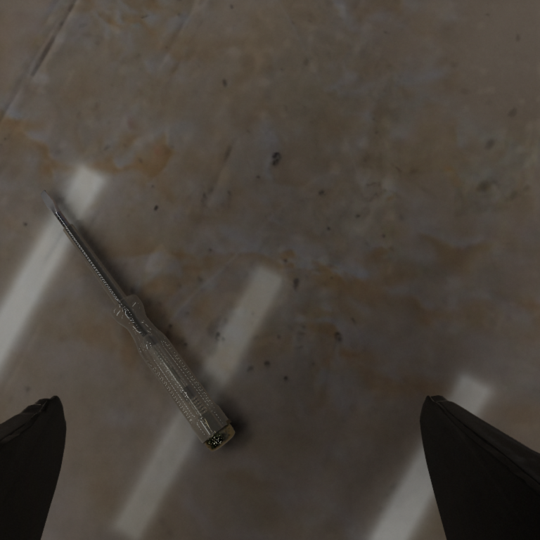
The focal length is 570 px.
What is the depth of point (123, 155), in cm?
26.3
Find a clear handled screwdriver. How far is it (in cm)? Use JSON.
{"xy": [219, 425], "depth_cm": 23.1}
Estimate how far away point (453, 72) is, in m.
0.242
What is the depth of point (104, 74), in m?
0.268
